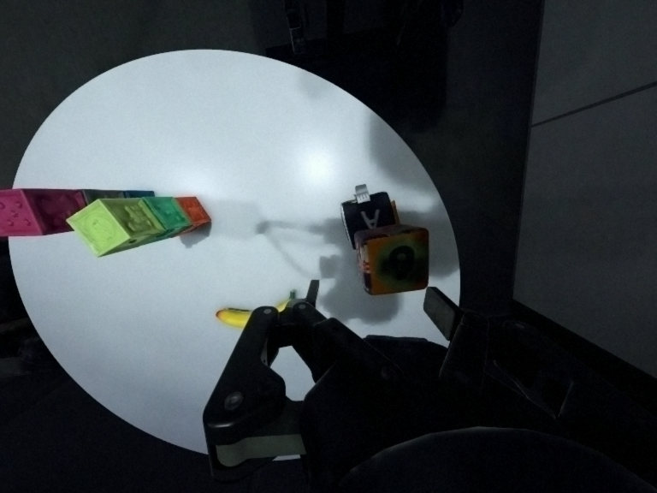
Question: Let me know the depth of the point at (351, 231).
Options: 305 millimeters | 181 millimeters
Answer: 305 millimeters

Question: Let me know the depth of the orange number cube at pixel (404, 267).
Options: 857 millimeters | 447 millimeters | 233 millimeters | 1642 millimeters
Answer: 233 millimeters

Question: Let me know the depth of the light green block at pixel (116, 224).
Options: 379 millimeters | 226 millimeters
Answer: 226 millimeters

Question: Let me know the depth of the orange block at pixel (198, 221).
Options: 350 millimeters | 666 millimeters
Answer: 350 millimeters

